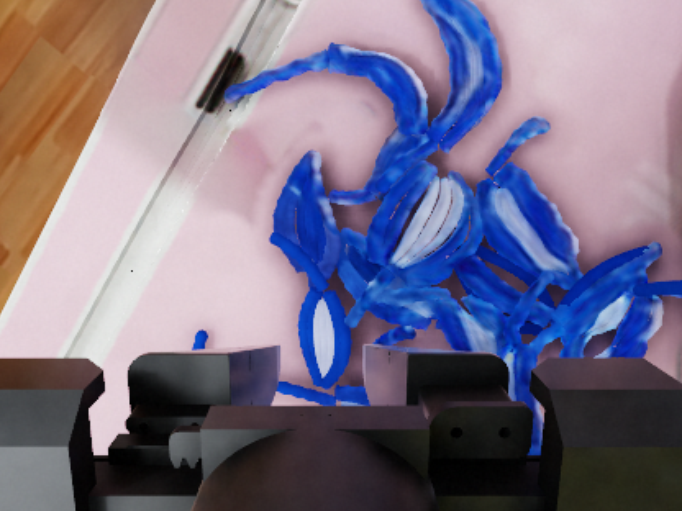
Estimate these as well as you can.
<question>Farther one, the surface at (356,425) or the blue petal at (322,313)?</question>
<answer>blue petal at (322,313)</answer>
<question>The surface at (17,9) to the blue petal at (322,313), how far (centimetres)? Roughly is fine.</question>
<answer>47</answer>
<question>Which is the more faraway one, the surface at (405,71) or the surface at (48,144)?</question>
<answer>surface at (48,144)</answer>
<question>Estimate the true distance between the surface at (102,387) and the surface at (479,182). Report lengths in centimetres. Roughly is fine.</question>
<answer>17</answer>
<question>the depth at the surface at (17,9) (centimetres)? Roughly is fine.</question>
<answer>47</answer>
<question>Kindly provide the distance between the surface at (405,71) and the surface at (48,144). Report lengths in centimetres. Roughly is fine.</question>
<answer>43</answer>
